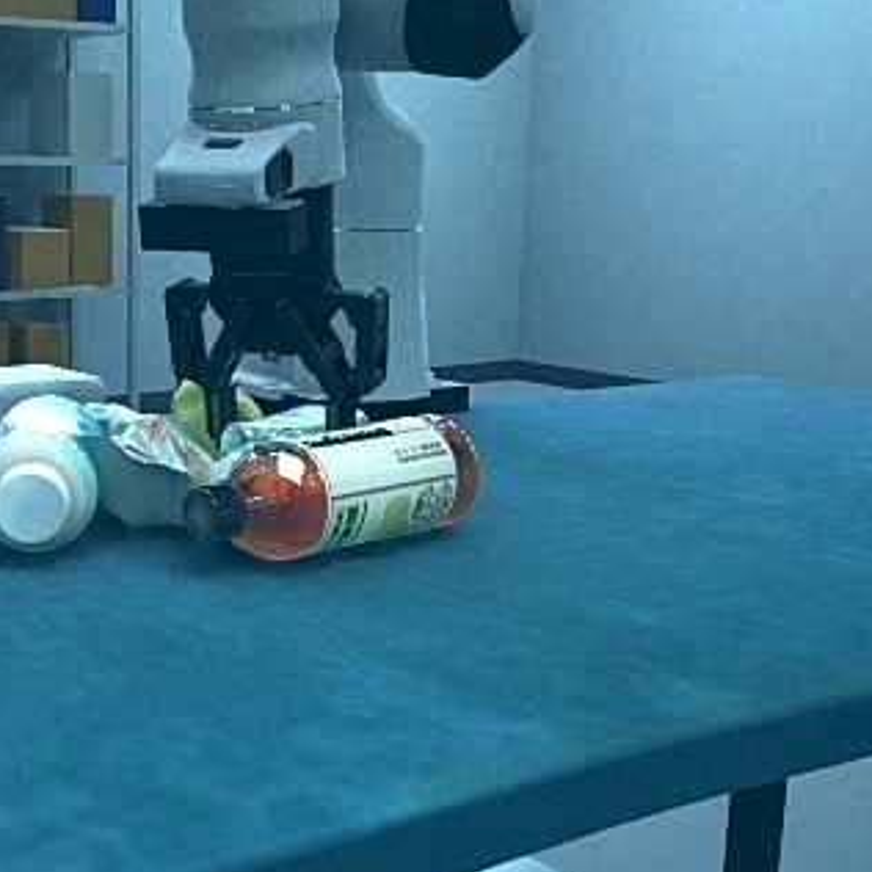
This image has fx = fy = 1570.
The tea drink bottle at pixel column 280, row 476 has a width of 64 mm.
